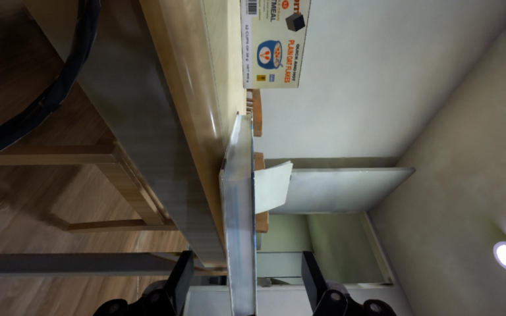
The book near 241,156 and the point at 178,207, which one is more close to the robot fingers?

book near 241,156

Which of the point at 218,101 and the point at 155,77 is closer to the fingertips?

point at 218,101

